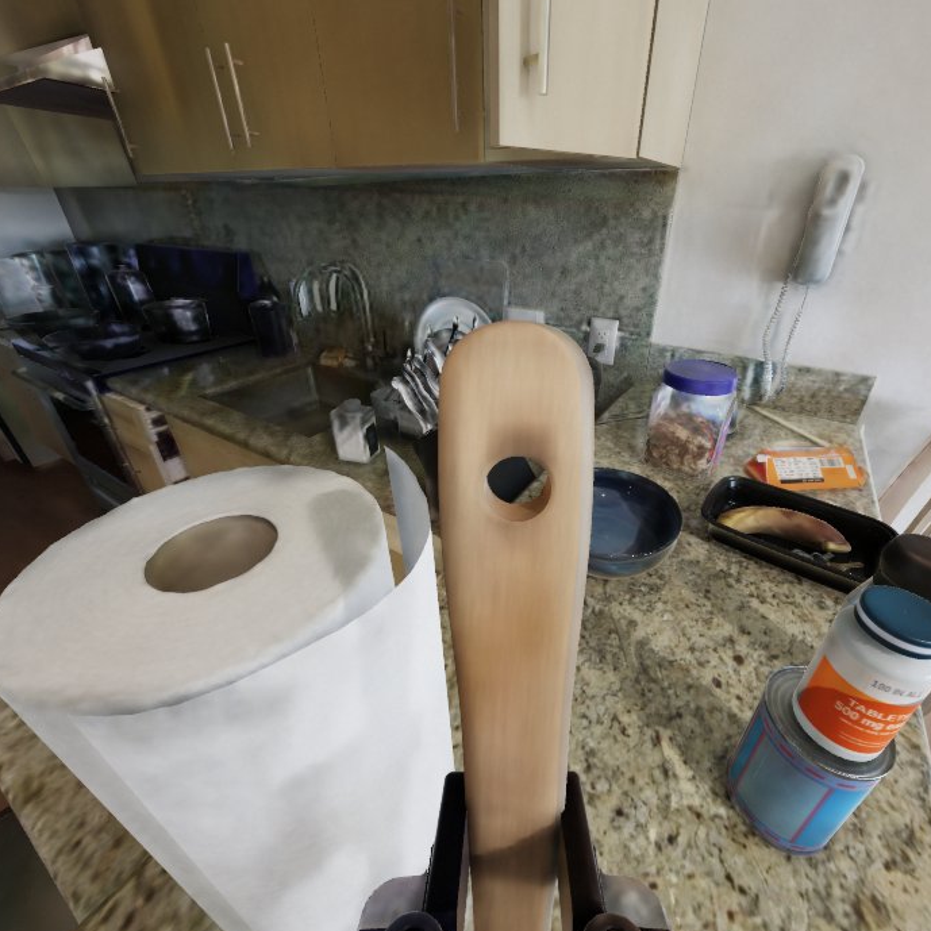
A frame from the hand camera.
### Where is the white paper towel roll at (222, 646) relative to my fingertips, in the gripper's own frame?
left: 9.6 cm / up: 3.2 cm / forward: 2.6 cm

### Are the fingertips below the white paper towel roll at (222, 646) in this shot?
yes

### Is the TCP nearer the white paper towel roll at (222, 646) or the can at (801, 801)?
closer: the white paper towel roll

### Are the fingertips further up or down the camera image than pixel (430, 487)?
down

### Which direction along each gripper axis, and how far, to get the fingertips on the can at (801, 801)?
right: 19.0 cm / down: 14.0 cm / forward: 16.2 cm

